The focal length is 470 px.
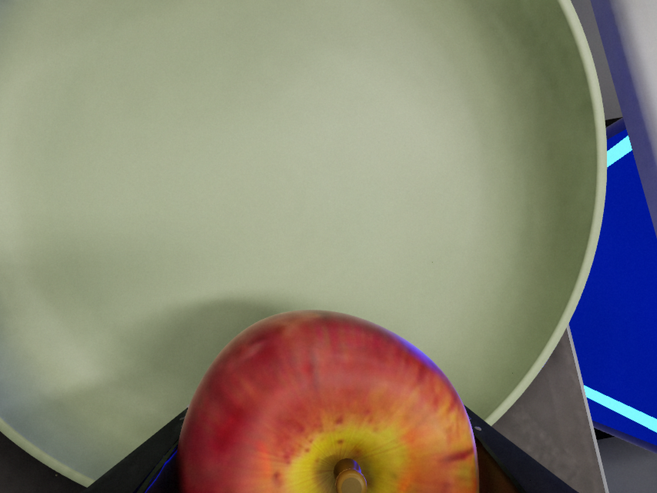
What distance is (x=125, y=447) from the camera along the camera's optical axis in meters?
0.148

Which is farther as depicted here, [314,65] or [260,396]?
[314,65]

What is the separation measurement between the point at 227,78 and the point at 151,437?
101 millimetres

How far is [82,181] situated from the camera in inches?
5.61

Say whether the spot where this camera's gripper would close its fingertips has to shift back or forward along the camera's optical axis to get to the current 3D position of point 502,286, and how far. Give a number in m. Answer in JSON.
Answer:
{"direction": "forward", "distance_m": 0.036}

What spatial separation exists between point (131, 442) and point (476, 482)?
4.29 inches

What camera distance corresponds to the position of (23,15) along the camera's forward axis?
5.05 inches

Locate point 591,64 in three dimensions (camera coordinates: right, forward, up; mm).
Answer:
(70, 128, 48)

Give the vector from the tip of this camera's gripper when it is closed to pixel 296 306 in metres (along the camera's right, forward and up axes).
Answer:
(-0.010, 0.036, 0.026)

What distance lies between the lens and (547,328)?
0.474 feet

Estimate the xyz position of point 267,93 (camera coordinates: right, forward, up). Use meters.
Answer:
(-0.019, 0.144, 0.047)

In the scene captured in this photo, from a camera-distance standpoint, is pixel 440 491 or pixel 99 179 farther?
pixel 99 179

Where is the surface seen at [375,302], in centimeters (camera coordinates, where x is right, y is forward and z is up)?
(1.6, 16.0, -1.9)

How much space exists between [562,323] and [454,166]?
58 millimetres

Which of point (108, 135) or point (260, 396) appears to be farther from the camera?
point (108, 135)

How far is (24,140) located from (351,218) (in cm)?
10.3

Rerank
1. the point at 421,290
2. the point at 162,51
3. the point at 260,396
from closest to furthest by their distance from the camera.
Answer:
1. the point at 260,396
2. the point at 162,51
3. the point at 421,290

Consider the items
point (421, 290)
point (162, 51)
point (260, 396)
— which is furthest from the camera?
point (421, 290)

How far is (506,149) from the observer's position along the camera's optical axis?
0.498 feet

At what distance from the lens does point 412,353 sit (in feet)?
0.324

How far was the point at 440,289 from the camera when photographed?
0.161m

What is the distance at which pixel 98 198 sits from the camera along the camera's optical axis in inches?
5.67

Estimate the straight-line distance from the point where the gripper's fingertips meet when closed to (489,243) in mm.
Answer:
81

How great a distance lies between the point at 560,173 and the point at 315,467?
0.363 feet

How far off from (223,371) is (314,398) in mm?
19

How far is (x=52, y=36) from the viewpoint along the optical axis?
13.3 cm

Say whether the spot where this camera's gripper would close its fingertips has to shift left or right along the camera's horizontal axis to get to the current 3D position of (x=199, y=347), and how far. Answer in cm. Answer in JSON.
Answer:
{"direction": "left", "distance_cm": 4.2}
